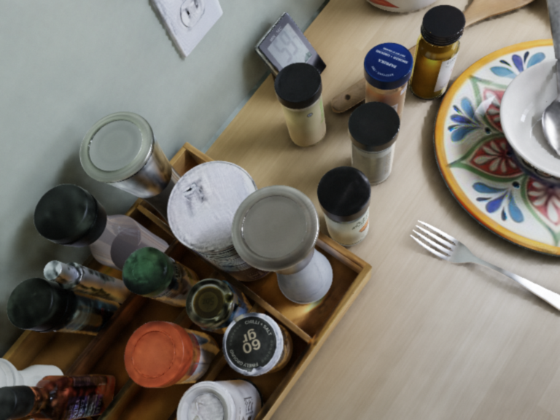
Operator: is the point at <25, 307> closer than 0.7 m to the camera
a) Yes
b) No
Robot: a
Operator: Which has more distance from the camera: the herb jar at <170, 287> or the point at <150, 172>?
a) the point at <150, 172>
b) the herb jar at <170, 287>
Robot: b
Operator: Please report the distance between the lens and the point at <332, 314>.
a) 0.433 m
b) 0.848 m
Robot: a
